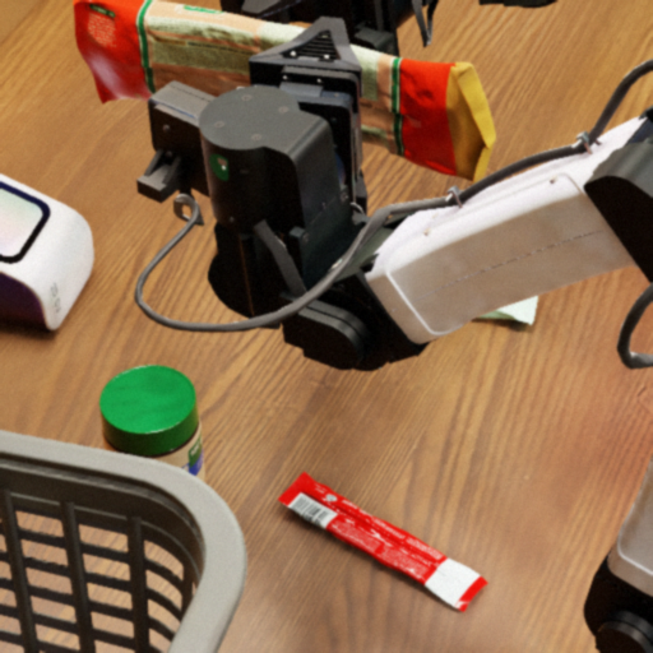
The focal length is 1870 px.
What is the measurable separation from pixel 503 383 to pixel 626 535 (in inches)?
15.01

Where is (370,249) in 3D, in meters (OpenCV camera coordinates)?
(0.024, -0.042, 1.019)

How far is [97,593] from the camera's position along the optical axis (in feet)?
4.08

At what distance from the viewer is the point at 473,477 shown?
4.296 ft

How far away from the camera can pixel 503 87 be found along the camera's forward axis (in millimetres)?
1638

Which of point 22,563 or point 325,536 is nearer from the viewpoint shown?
point 22,563

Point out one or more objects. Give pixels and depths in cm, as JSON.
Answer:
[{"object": "grey plastic basket", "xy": [44, 469], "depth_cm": 95.9}, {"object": "red stick packet", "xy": [375, 542], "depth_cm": 125.7}]

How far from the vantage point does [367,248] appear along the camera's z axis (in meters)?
1.02

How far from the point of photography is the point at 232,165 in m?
0.99

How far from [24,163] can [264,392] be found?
345 millimetres

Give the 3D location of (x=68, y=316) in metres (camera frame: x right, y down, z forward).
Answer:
(-0.198, -0.007, 1.440)

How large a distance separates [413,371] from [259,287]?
1.181ft

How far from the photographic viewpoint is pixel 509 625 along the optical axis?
121.6cm

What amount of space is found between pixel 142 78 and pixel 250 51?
89 mm

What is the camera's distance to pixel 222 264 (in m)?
1.05

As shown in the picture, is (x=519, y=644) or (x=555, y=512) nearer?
(x=519, y=644)

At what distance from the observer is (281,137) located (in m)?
0.99

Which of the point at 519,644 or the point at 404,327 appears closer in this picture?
the point at 404,327
